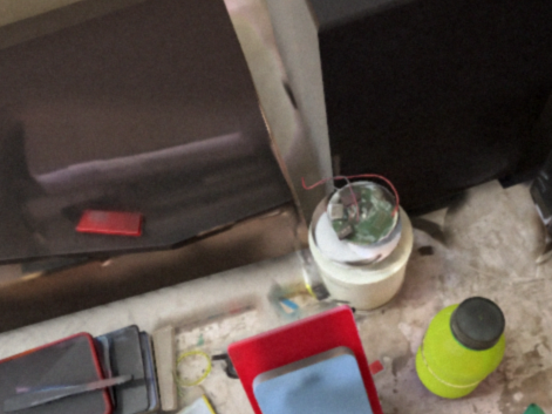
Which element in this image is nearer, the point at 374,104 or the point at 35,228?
the point at 374,104

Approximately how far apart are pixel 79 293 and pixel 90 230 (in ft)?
0.31

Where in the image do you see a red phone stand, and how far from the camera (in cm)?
(339, 324), 35.0 cm

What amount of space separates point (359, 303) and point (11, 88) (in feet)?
1.51

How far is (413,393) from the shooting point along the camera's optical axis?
18.61 inches

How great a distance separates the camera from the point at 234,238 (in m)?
0.50

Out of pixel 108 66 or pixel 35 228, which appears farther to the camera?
pixel 108 66

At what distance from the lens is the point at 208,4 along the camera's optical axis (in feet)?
1.97

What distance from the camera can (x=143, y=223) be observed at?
0.47 metres

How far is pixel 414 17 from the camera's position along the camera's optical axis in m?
0.33

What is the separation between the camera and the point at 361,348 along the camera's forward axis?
0.36 m

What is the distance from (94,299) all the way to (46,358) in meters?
0.08

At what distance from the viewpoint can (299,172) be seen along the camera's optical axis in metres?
0.61

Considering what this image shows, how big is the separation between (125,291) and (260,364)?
0.24 meters

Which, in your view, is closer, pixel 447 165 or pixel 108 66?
pixel 447 165

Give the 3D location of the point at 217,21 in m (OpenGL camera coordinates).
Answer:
(-0.068, 0.214, -0.582)

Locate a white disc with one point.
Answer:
(322, 241)

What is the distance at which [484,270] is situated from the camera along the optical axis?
1.697 feet

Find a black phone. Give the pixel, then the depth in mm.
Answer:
(104, 346), 493 mm

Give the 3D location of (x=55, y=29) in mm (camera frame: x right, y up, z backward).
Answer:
(-281, 226, -642)
